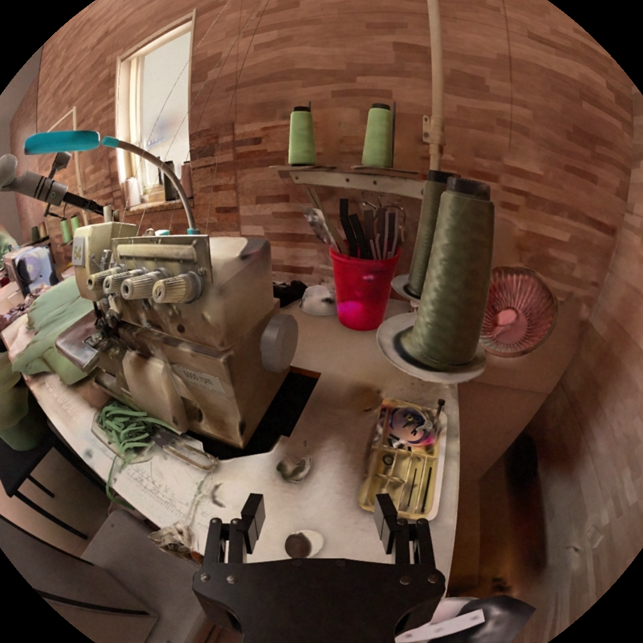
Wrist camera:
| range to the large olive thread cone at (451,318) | 22.1 centimetres |
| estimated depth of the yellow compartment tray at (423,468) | 24.0 centimetres |
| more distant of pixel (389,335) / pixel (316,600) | pixel (389,335) |
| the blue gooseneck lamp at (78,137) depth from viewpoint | 12.8 centimetres |
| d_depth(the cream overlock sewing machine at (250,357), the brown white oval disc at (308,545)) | 7.9 centimetres |
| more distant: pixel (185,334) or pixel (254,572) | pixel (185,334) |
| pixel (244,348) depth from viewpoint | 24.5 centimetres |
